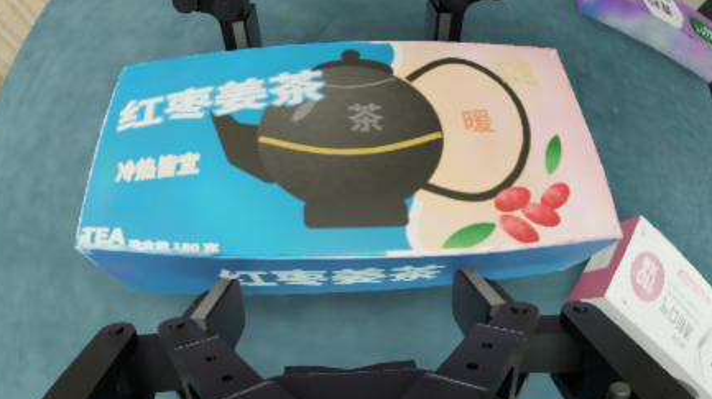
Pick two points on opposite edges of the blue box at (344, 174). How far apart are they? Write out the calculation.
Real size ≈ 10.3 cm
Opposite edges: (339, 42), (350, 292)
Size in pixels = √((350 − 339)² + (292 − 42)²) = 250 px
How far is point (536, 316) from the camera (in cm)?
9.7
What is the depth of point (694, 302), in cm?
17.5
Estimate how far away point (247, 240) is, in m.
0.119
